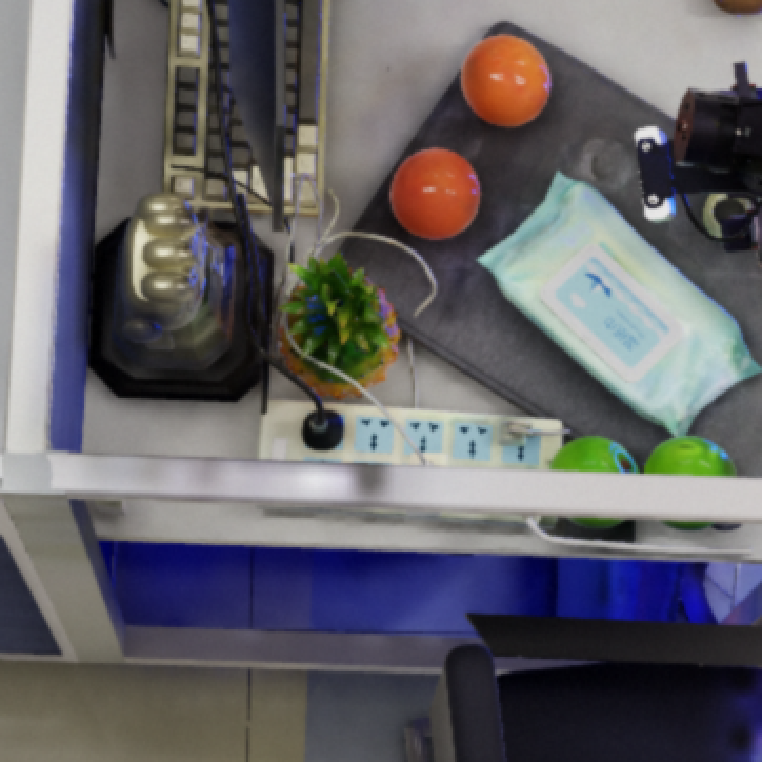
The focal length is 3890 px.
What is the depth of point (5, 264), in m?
3.31
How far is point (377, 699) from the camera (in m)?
4.00
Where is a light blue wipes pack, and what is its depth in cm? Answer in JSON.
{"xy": [685, 352], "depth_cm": 328.2}
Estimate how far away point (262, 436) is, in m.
3.27
